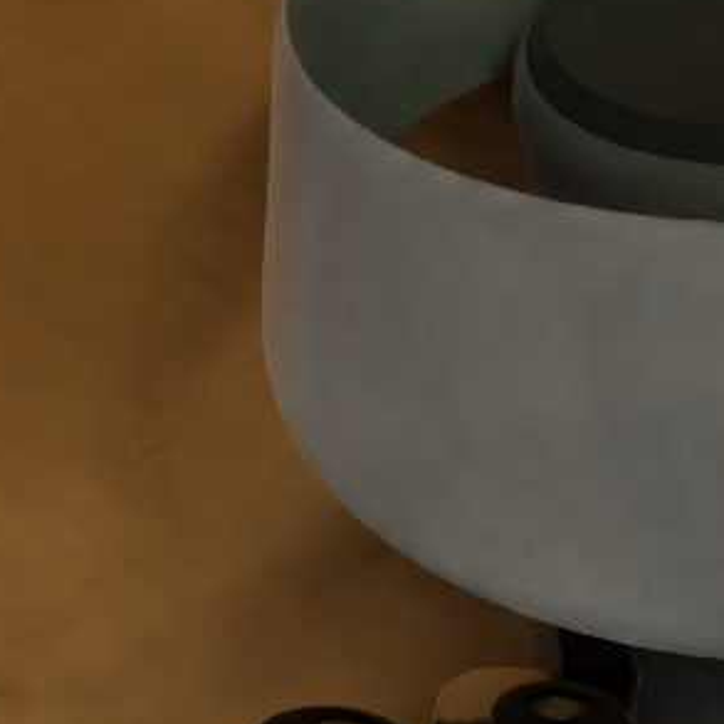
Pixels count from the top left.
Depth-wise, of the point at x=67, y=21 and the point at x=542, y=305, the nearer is the point at x=542, y=305.
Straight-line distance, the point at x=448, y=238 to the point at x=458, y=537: 2.0 centimeters.
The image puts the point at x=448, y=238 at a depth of 9.0 centimeters.
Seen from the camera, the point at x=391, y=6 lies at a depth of 13.4 centimeters.
